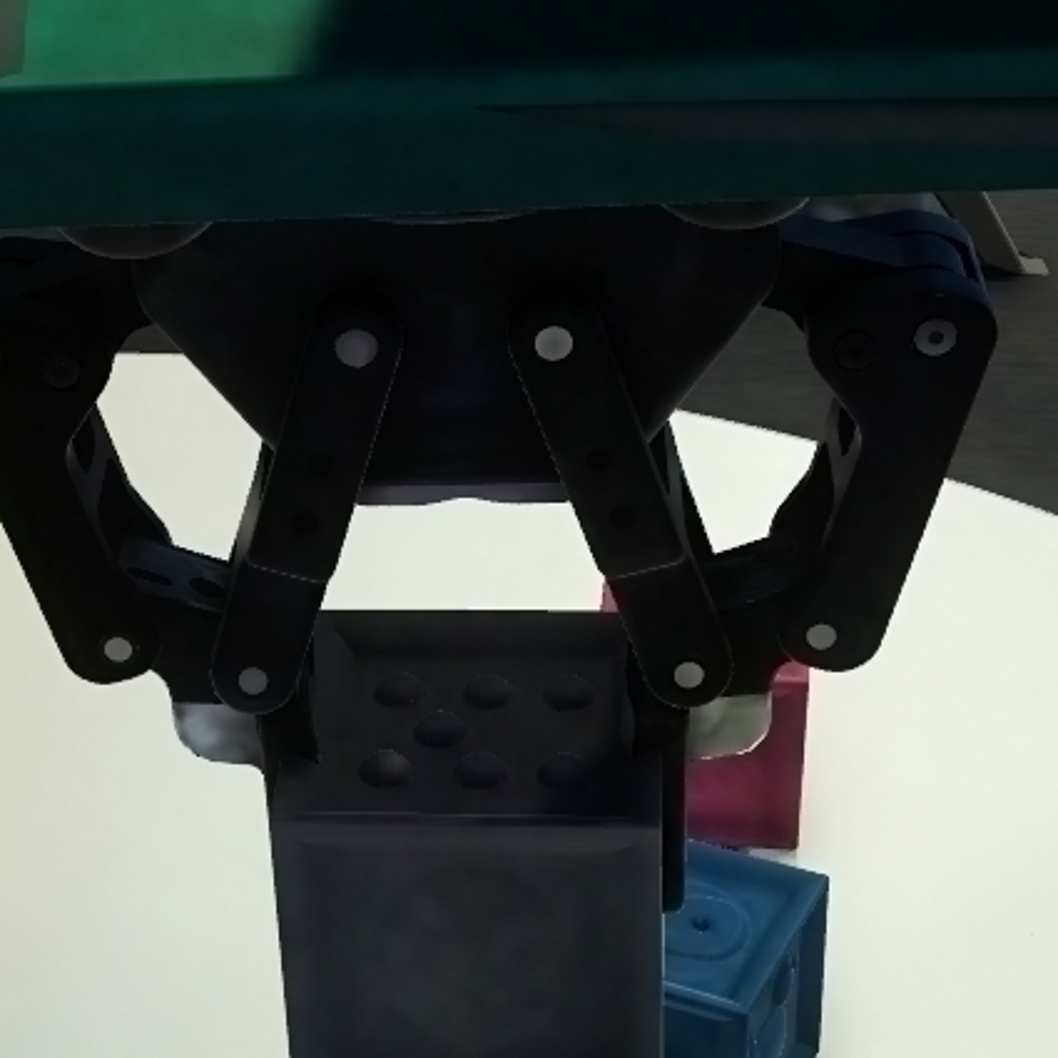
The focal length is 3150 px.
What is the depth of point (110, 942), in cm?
78.4
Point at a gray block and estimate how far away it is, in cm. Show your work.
Pixel: (504, 765)
Edges: (271, 866), (662, 866)
Span in pixels = 662 − 271 = 391 px
Real span ≈ 5.4 cm
Distance from the camera = focal length × real span ÷ span in pixels = 3150 × 5.4 ÷ 391 = 43.5 cm
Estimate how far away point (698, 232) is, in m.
0.400
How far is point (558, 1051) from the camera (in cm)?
45.4
